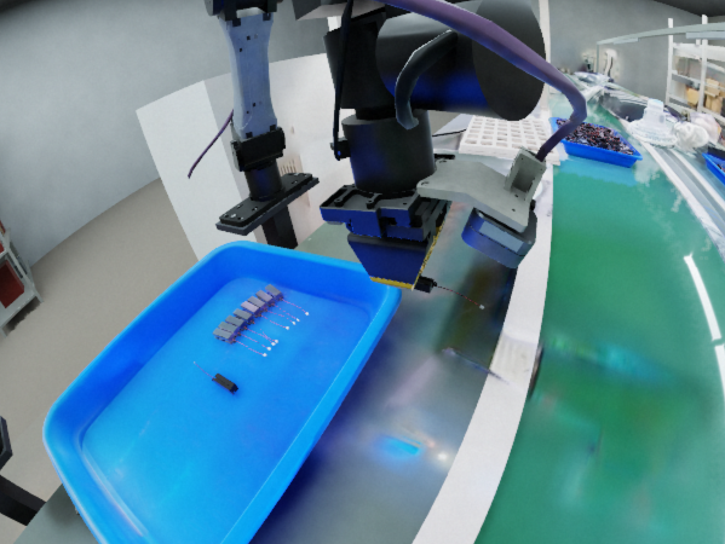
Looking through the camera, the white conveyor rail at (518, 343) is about 27.9 cm away.
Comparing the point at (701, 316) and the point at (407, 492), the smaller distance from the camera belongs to the point at (407, 492).
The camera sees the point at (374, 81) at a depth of 15.4 cm.
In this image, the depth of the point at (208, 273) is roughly 39.1 cm.
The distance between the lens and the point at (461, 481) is 19.1 cm.
